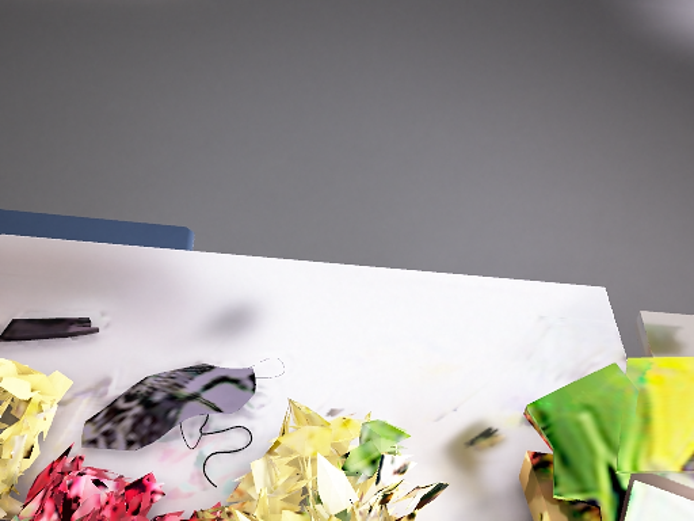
viewer distance to the surface at [630, 518]	1110mm
the surface at [588, 396] z distance from camera	1207mm
3D distance between the surface at [233, 501] and the surface at [588, 396]	351mm
viewer distance to the surface at [2, 333]	1264mm
